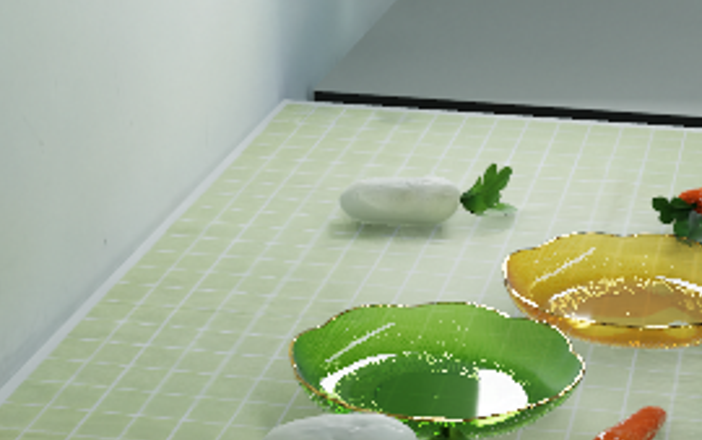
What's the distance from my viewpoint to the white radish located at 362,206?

Roughly 2.05 m.

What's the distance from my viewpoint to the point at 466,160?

Roughly 2.29 m.

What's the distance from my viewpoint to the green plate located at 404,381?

Roughly 1.68 m.

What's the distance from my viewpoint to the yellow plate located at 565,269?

Roughly 1.92 m.

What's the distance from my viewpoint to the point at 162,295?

Roughly 1.88 m.

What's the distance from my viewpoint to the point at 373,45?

Roughly 2.82 m.

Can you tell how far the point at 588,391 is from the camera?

It's roughly 1.67 m from the lens.

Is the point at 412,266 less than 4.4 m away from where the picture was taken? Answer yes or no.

Yes.

